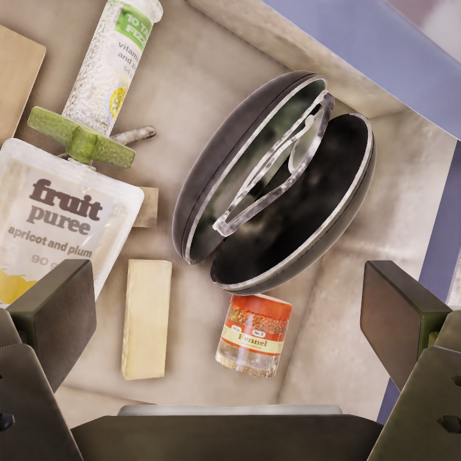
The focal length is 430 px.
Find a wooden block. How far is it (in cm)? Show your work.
Position in the image: (143, 361)
Endpoints: (142, 378), (150, 259)
Size in pixels = √((150 - 142)² + (378 - 259)²) = 119 px
True size ≈ 7.6 cm
Distance from the camera = focal length · true size / size in pixels = 430 · 7.6 / 119 = 27.5 cm
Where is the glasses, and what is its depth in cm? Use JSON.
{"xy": [303, 143], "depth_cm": 32.2}
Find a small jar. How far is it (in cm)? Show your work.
Position in the image: (244, 331)
Endpoints: (221, 334), (281, 350)
Size in pixels = √((281 - 221)² + (350 - 334)²) = 62 px
True size ≈ 4.2 cm
Distance from the camera = focal length · true size / size in pixels = 430 · 4.2 / 62 = 29.1 cm
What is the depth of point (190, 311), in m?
0.308
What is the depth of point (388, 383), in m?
0.267
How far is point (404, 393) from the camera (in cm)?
4.9
